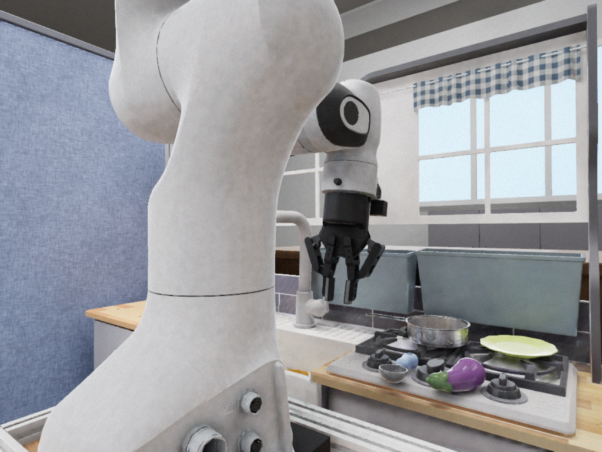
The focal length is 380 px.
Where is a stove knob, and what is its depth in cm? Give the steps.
Position in the image: (499, 388)
Edges: (493, 379), (511, 399)
Size in the image = √((511 - 493)² + (399 - 379)²) = 27 px
True size ≈ 3.0 cm
Distance = focal length × true size / size in the image = 380 × 3.0 / 27 = 42.2 cm
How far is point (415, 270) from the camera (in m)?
0.733
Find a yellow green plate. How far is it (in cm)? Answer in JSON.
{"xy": [522, 350], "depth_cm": 52.9}
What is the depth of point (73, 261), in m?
0.985
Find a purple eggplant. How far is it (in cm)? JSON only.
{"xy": [465, 374], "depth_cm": 44.4}
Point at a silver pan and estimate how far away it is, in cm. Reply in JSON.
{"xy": [425, 326], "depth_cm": 64.3}
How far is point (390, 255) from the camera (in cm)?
72.1
